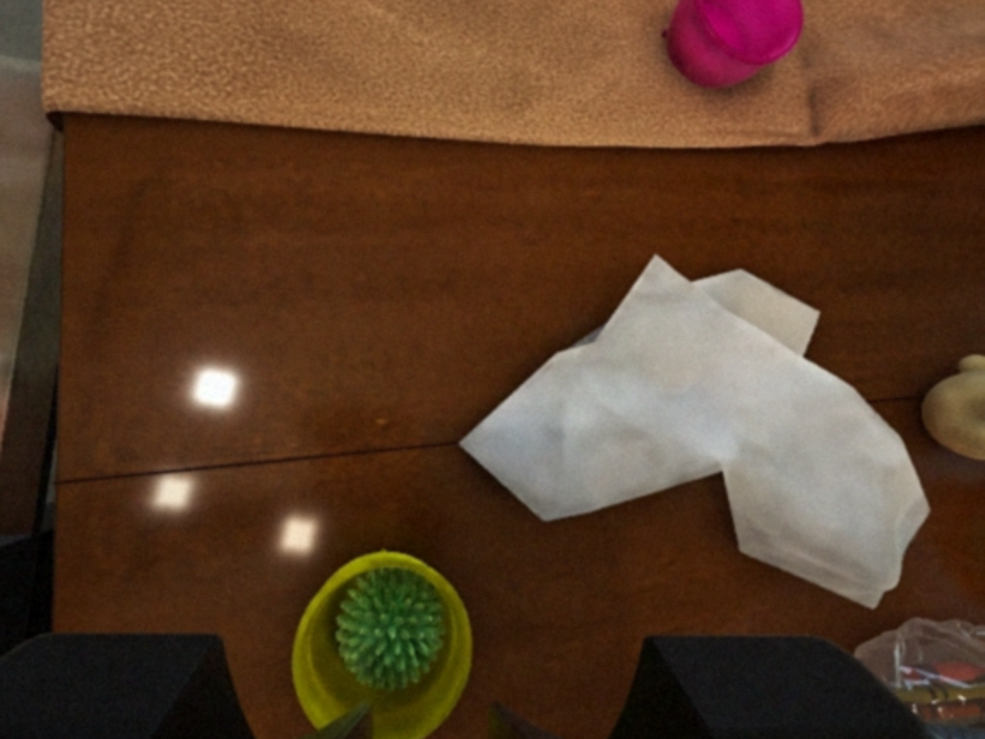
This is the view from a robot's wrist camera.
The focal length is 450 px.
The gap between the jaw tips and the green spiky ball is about 25 mm.
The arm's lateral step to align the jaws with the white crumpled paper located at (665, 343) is 106 mm to the right.
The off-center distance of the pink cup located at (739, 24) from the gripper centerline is 167 mm to the right.
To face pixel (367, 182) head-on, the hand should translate 30 mm to the left and 163 mm up.
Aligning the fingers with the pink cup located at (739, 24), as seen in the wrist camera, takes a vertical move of 252 mm up.
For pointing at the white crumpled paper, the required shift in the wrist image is up.
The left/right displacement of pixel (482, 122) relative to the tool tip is 25 mm to the right.
